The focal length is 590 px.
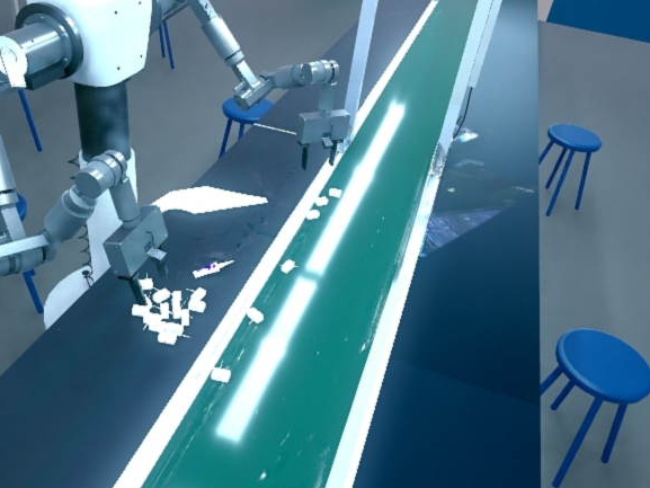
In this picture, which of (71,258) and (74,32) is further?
(71,258)

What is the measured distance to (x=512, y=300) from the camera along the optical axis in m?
1.659

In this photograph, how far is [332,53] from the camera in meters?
3.141

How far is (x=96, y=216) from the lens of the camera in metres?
1.787

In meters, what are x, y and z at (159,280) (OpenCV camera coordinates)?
(-0.430, 0.094, 1.516)

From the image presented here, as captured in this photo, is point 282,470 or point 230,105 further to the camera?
point 230,105

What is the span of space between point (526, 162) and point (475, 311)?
101.5 cm

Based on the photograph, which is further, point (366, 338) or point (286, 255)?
point (286, 255)

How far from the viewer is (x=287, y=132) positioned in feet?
7.568

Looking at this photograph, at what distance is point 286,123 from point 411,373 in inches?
51.75

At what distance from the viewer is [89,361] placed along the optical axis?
127.3 cm

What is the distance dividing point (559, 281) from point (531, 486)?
206.9cm

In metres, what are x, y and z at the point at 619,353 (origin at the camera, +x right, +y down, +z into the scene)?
(0.977, 0.364, 2.001)

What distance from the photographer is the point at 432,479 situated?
1.167 metres

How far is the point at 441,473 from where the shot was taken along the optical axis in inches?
46.47

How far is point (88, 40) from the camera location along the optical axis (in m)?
1.387

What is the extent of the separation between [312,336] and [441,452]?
398 millimetres
